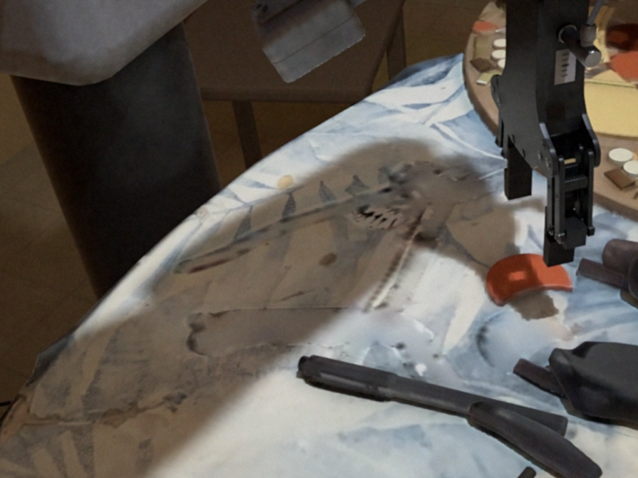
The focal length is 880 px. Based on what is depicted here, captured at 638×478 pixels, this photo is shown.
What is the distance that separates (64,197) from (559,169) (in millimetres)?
391

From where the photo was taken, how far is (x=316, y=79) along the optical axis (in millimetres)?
1434

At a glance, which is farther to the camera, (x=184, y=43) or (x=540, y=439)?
(x=184, y=43)

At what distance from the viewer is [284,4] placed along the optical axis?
0.388 m

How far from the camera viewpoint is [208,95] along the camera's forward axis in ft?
4.819

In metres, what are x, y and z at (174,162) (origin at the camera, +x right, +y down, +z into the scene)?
(-0.107, -0.056, 0.649)

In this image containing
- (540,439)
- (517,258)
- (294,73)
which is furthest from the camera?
(517,258)

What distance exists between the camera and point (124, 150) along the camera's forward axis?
24.52 inches

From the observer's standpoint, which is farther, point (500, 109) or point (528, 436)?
point (500, 109)

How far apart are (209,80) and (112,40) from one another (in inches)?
37.47

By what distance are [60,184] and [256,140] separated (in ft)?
4.356

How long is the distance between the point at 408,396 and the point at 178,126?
11.22 inches

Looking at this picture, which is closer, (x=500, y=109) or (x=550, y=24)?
(x=550, y=24)

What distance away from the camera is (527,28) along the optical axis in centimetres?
41.7

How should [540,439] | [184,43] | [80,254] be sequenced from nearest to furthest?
[540,439]
[184,43]
[80,254]

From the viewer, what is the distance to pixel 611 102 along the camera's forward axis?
64.5cm

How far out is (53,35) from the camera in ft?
1.717

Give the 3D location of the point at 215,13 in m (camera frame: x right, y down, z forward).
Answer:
(-0.197, -0.430, 1.681)

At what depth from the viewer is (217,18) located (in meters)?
1.663

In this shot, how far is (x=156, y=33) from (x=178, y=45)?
4.2 cm

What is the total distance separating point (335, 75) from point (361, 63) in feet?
0.174

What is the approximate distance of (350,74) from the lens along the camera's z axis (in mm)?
1433

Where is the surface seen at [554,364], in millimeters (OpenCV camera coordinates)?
(123, 66, 458)
